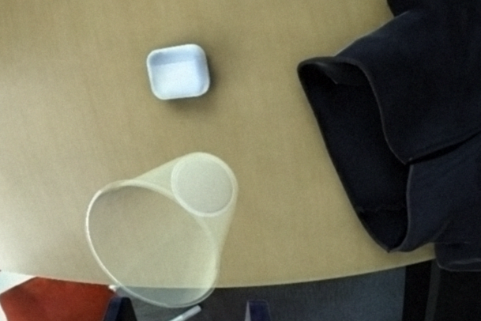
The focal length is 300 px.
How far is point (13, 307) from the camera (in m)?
0.704
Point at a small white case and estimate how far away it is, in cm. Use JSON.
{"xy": [178, 76], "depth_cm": 24.0}
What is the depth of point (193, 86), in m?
0.238
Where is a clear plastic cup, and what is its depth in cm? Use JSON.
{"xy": [159, 235], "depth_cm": 25.0}
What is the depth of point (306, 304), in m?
1.080
